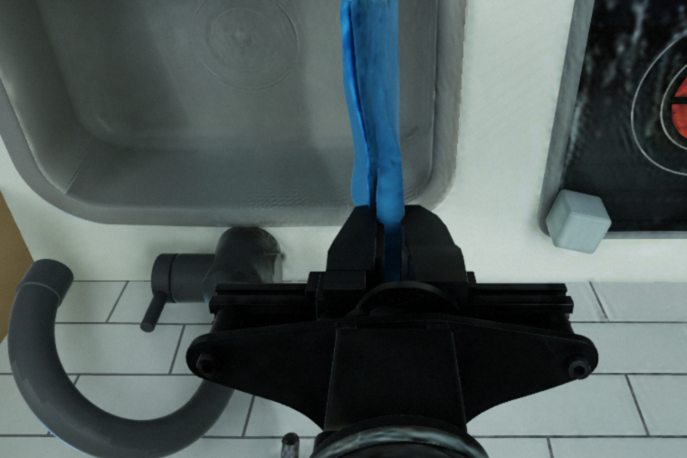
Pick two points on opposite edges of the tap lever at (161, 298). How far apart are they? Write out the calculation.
Real size ≈ 4.2 cm
Endpoints: (156, 324), (171, 253)
Apparent size = √((171 - 156)² + (324 - 253)²) = 73 px
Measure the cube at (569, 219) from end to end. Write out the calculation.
Real size ≈ 3.4 cm
Endpoints: (548, 215), (608, 228)
Apparent size = √((608 - 548)² + (228 - 215)²) = 61 px
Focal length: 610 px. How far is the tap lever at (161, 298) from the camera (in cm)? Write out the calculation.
Depth = focal length · real size / apparent size = 610 · 4.2 / 73 = 35.1 cm
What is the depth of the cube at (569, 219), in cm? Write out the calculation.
Depth = focal length · real size / apparent size = 610 · 3.4 / 61 = 34.0 cm
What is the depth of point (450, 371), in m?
0.132
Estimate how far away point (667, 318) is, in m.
0.361
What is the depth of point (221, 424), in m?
0.306
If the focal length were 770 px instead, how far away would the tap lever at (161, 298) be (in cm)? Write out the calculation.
Depth = focal length · real size / apparent size = 770 · 4.2 / 73 = 44.3 cm
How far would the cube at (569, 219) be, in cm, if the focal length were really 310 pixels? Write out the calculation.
Depth = focal length · real size / apparent size = 310 · 3.4 / 61 = 17.3 cm
